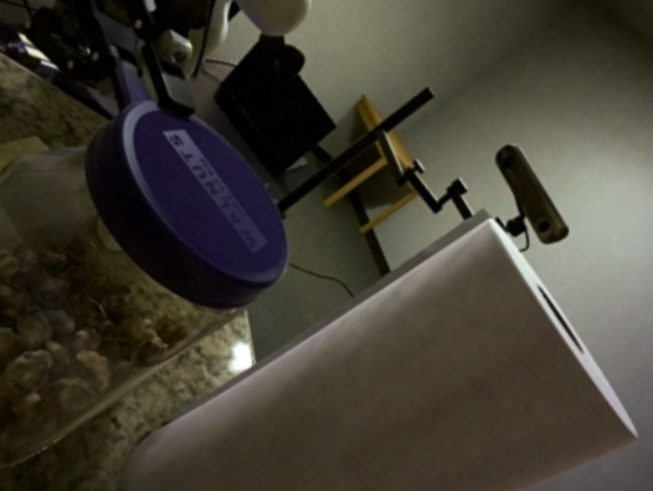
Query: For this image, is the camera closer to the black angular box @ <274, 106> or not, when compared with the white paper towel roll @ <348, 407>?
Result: nope
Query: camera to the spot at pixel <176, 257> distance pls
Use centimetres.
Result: 20.6
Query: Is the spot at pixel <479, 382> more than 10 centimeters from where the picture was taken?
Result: yep
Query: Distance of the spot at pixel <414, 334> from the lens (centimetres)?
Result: 22.5
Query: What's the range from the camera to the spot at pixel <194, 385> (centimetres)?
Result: 41.3
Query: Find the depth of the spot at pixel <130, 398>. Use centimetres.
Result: 35.8
